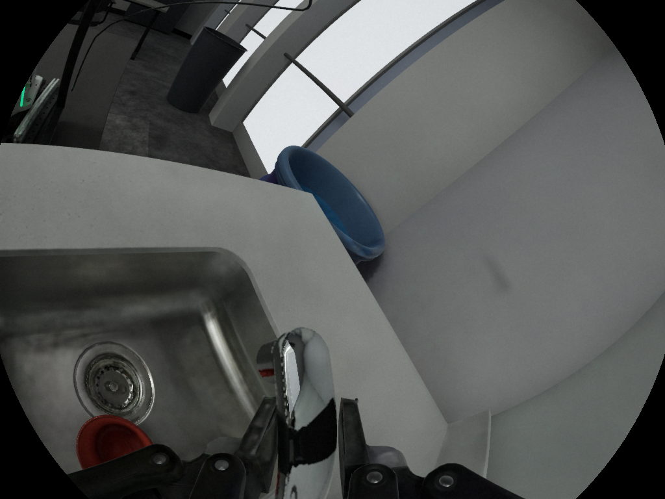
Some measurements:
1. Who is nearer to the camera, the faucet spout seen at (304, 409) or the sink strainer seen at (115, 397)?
faucet spout
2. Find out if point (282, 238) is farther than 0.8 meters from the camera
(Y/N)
N
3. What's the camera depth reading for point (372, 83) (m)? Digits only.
1.392
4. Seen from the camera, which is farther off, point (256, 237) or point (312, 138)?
point (312, 138)
